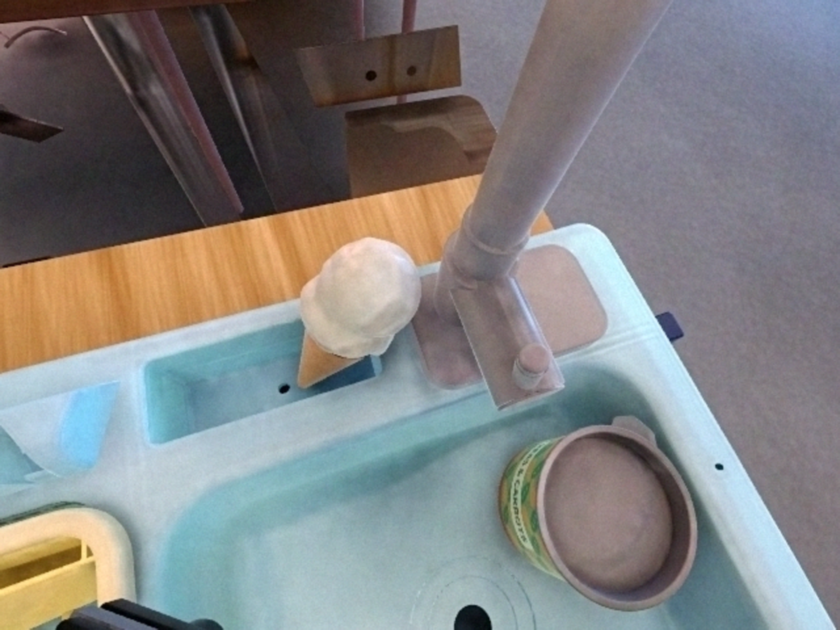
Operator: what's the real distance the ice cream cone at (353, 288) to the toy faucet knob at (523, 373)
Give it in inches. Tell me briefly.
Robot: Approximately 2.5 inches.
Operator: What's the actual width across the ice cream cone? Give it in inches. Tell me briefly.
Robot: Maybe 1.8 inches.
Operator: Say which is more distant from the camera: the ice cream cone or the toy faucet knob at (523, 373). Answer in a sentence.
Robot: The ice cream cone, it's more distant.
